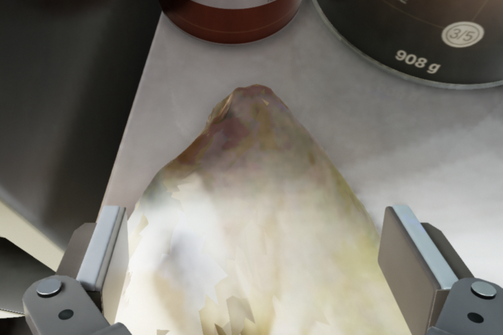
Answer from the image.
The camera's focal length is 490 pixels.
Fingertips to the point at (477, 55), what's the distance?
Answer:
15 centimeters.
